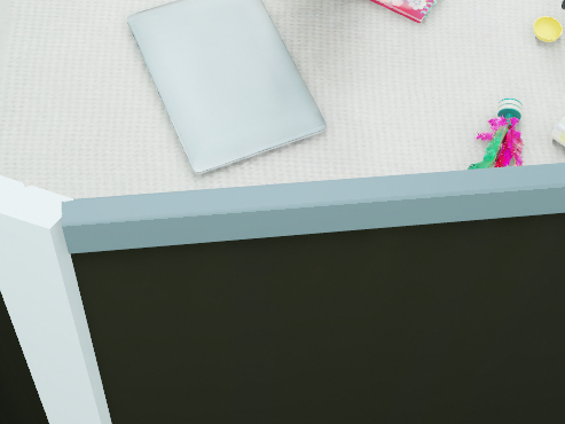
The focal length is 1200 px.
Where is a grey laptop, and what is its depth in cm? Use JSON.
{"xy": [235, 47], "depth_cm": 185.5}
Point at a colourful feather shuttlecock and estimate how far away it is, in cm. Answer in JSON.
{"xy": [509, 110], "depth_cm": 183.4}
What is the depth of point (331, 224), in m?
0.591
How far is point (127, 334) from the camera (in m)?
0.669
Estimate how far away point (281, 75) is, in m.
1.838
